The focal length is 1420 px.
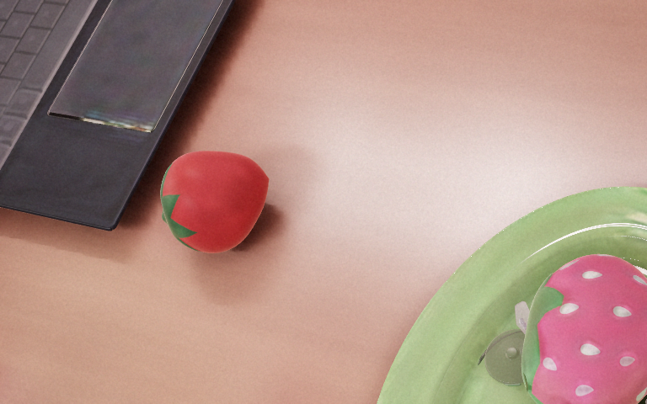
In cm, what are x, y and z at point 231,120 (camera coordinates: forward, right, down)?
(78.5, -5.1, -4.5)

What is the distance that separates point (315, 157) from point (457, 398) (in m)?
0.170

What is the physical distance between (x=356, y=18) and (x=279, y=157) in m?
0.096

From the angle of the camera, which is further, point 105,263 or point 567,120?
point 105,263

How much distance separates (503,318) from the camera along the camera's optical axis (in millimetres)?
650

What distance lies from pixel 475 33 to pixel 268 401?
227 millimetres

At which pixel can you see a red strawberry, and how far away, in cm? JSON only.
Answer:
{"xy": [222, 202], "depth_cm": 70.1}

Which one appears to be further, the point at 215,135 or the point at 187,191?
the point at 215,135

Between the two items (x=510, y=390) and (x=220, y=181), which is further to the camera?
(x=220, y=181)

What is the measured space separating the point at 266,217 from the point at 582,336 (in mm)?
211

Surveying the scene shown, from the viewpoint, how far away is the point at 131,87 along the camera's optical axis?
801mm

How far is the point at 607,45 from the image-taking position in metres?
0.719

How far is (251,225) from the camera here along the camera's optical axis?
2.360ft

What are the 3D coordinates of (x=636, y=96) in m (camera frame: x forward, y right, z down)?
(0.696, 0.153, -0.052)

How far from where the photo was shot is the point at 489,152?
71.0 centimetres

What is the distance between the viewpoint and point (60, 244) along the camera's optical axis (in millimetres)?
782

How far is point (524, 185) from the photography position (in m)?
0.692

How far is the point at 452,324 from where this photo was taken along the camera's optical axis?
0.650 meters
